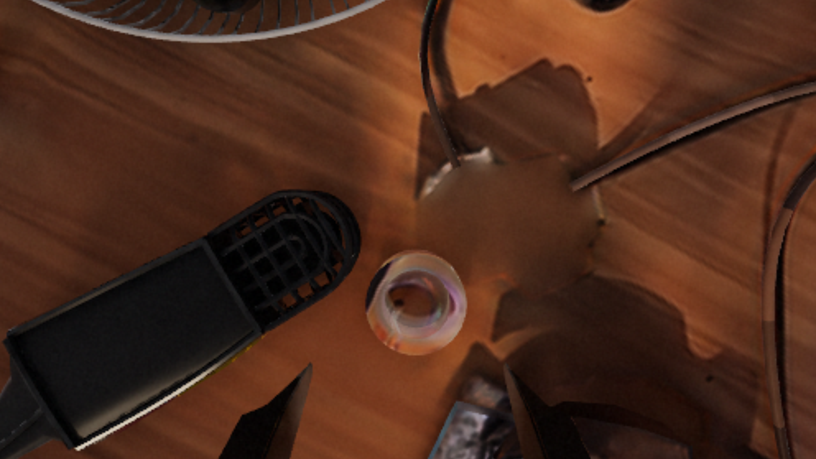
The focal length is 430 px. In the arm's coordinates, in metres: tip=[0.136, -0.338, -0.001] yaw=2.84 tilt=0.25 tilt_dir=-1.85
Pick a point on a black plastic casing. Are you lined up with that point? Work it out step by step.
Black plastic casing: pixel (206, 318)
Spot straight below the gripper: (411, 315)
Gap right in the picture ≈ -0.091 m
Gap up in the picture ≈ 0.008 m
Picture right, in the arm's axes = (cos(yaw), sin(yaw)) = (cos(2.84), sin(2.84)) = (-0.955, 0.297)
Picture up, in the arm's axes = (-sin(yaw), cos(yaw)) = (-0.297, -0.955)
Move = gap right × picture right + gap up × picture up = -0.091 × (-0.955, 0.297) + 0.008 × (-0.297, -0.955) = (0.085, -0.035) m
Target = tip + move = (0.136, -0.338) + (0.085, -0.035) = (0.221, -0.373) m
Distance to move = √(0.085² + (-0.035)²) = 0.092 m
Lined up (within 0.02 m)? 0.092 ≥ 0.02, so no
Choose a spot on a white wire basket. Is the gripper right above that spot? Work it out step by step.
White wire basket: pixel (60, 7)
Spot straight below the gripper: (411, 315)
Gap right in the picture ≈ -0.152 m
Gap up in the picture ≈ 0.145 m
Picture right, in the arm's axes = (cos(yaw), sin(yaw)) = (cos(2.84), sin(2.84)) = (-0.955, 0.297)
Picture up, in the arm's axes = (-sin(yaw), cos(yaw)) = (-0.297, -0.955)
Move = gap right × picture right + gap up × picture up = -0.152 × (-0.955, 0.297) + 0.145 × (-0.297, -0.955) = (0.102, -0.184) m
Target = tip + move = (0.136, -0.338) + (0.102, -0.184) = (0.238, -0.522) m
Distance to move = √(0.102² + (-0.184)²) = 0.210 m
Lined up (within 0.02 m)? 0.210 ≥ 0.02, so no
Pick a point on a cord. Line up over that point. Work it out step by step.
Cord: pixel (777, 234)
Spot straight below the gripper: (411, 315)
Gap right in the picture ≈ 0.183 m
Gap up in the picture ≈ 0.044 m
Picture right, in the arm's axes = (cos(yaw), sin(yaw)) = (cos(2.84), sin(2.84)) = (-0.955, 0.297)
Picture up, in the arm's axes = (-sin(yaw), cos(yaw)) = (-0.297, -0.955)
Move = gap right × picture right + gap up × picture up = 0.183 × (-0.955, 0.297) + 0.044 × (-0.297, -0.955) = (-0.188, 0.012) m
Target = tip + move = (0.136, -0.338) + (-0.188, 0.012) = (-0.052, -0.326) m
Distance to move = √((-0.188)² + 0.012²) = 0.188 m
Lined up to begin with (within 0.02 m)? 0.188 ≥ 0.02, so no
